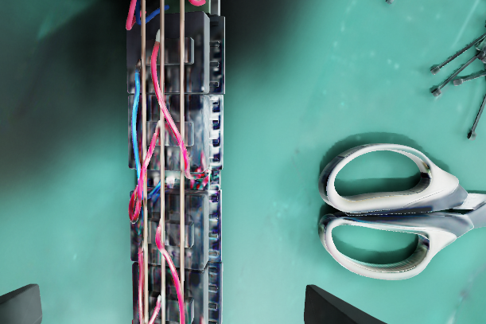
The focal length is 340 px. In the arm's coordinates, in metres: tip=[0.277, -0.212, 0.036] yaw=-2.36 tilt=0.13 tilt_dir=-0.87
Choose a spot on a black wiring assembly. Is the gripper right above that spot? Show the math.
Black wiring assembly: pixel (165, 37)
Going straight down, the gripper lands at: (180, 233)
Offset right in the image ≈ -0.009 m
Offset up in the image ≈ 0.105 m
Image right, in the arm's axes = (cos(yaw), sin(yaw)) = (cos(-2.36), sin(-2.36)) = (-0.710, -0.704)
Image up, in the arm's axes = (-sin(yaw), cos(yaw)) = (0.704, -0.710)
Move = offset right × image right + offset up × image up = -0.009 × (-0.710, -0.704) + 0.105 × (0.704, -0.710) = (0.080, -0.068) m
New position = tip + move = (0.277, -0.212) + (0.080, -0.068) = (0.357, -0.280) m
Length of the move = √(0.080² + (-0.068)²) = 0.105 m
Lined up (within 0.02 m)? 0.105 ≥ 0.02, so no
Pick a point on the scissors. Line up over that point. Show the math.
Scissors: pixel (401, 218)
Going straight down, the gripper lands at: (180, 233)
Offset right in the image ≈ 0.134 m
Offset up in the image ≈ -0.001 m
Image right, in the arm's axes = (cos(yaw), sin(yaw)) = (cos(-2.36), sin(-2.36)) = (-0.710, -0.704)
Image up, in the arm's axes = (-sin(yaw), cos(yaw)) = (0.704, -0.710)
Move = offset right × image right + offset up × image up = 0.134 × (-0.710, -0.704) + (-0.001) × (0.704, -0.710) = (-0.096, -0.094) m
New position = tip + move = (0.277, -0.212) + (-0.096, -0.094) = (0.181, -0.306) m
Length of the move = √((-0.096)² + (-0.094)²) = 0.134 m
Lined up before the move (within 0.02 m)? 0.134 ≥ 0.02, so no
